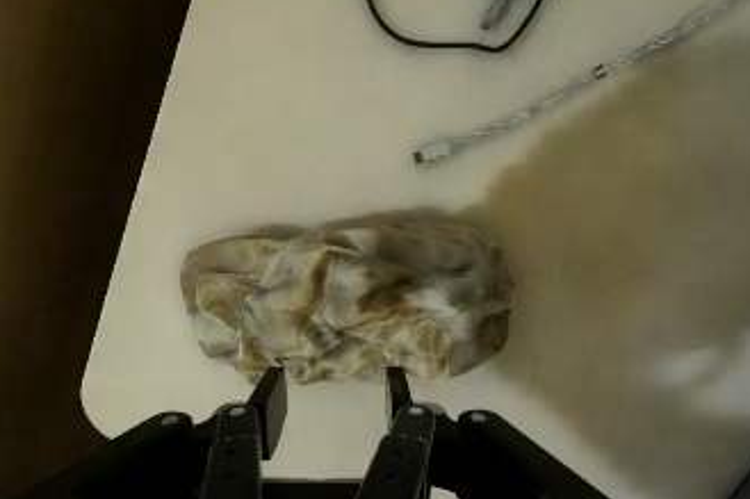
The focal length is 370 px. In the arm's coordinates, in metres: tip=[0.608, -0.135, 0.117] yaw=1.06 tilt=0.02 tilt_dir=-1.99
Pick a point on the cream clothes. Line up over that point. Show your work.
Cream clothes: at (427, 304)
Where the gripper would land: (349, 330)
Error right in the image ~ 0.055 m
Error up in the image ~ 0.016 m
Image right, in the arm's axes = (cos(yaw), sin(yaw)) = (cos(1.06), sin(1.06)) = (0.489, 0.872)
Image up, in the arm's axes = (-sin(yaw), cos(yaw)) = (-0.872, 0.489)
Move = error right * image right + error up * image up = 0.055 * (0.489, 0.872) + 0.016 * (-0.872, 0.489) = (0.013, 0.056) m
New position = tip + move = (0.608, -0.135) + (0.013, 0.056) = (0.621, -0.079) m
Length of the move = sqrt(0.013**2 + 0.056**2) = 0.057 m
Lined up to begin with (within 0.02 m)? 0.057 >= 0.02, so no
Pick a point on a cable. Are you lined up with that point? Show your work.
Cable: at (427, 153)
Where the gripper would land: (349, 330)
Error right in the image ~ 0.057 m
Error up in the image ~ 0.123 m
Image right, in the arm's axes = (cos(yaw), sin(yaw)) = (cos(1.06), sin(1.06)) = (0.489, 0.872)
Image up, in the arm's axes = (-sin(yaw), cos(yaw)) = (-0.872, 0.489)
Move = error right * image right + error up * image up = 0.057 * (0.489, 0.872) + 0.123 * (-0.872, 0.489) = (-0.079, 0.110) m
New position = tip + move = (0.608, -0.135) + (-0.079, 0.110) = (0.529, -0.025) m
Length of the move = sqrt((-0.079)**2 + 0.110**2) = 0.135 m
Lined up (within 0.02 m)? 0.135 >= 0.02, so no
